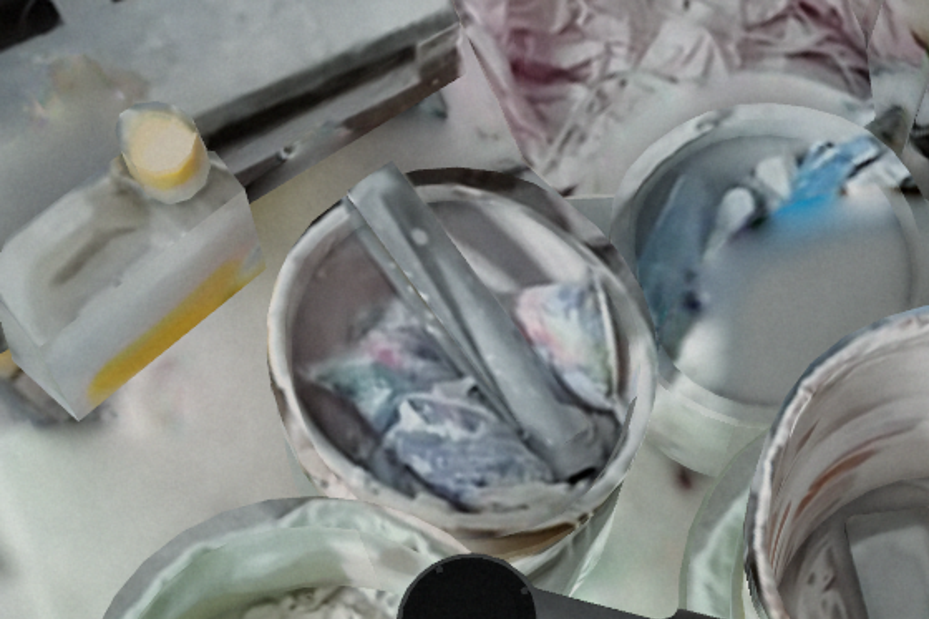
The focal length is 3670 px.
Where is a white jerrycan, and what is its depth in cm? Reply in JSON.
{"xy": [78, 342], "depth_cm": 246.7}
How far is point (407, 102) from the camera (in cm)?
270.2
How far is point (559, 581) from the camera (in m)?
2.62
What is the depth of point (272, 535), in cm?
223.7
